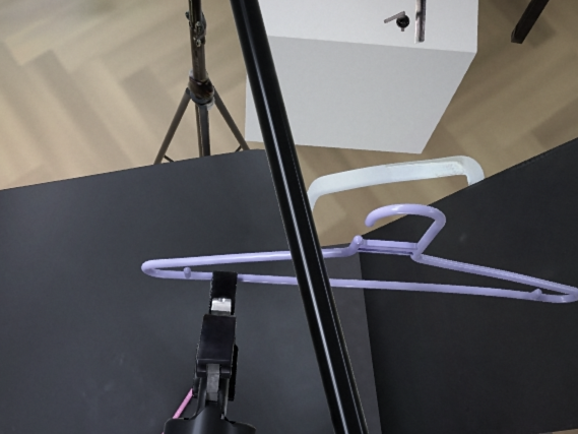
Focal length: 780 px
* **point column 249, row 420 → the black pole at column 283, row 158 length:** 0.76 m
* **the purple hanger at column 411, row 208 → point column 476, row 210 length:** 0.92 m
* **point column 274, row 233 → point column 129, row 183 length:** 0.27 m
* **point column 63, row 220 → point column 103, row 195 length:** 0.08 m
